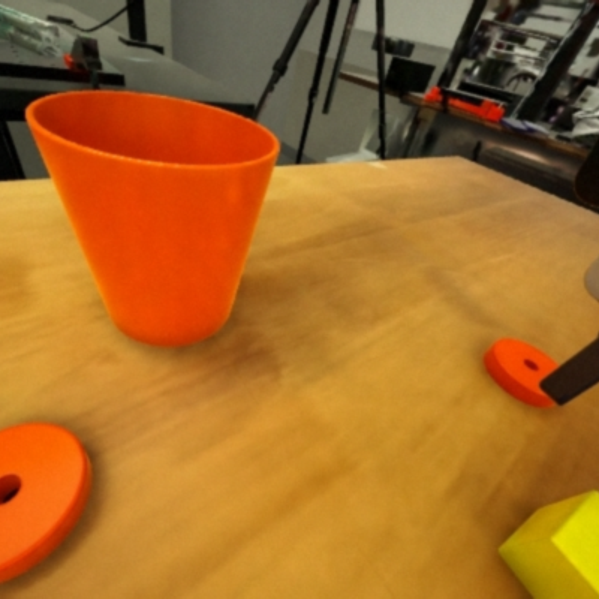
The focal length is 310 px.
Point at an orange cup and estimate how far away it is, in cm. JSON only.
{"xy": [190, 213], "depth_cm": 9.0}
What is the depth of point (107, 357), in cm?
13.0
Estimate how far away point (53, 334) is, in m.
0.133
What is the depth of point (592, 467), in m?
0.134
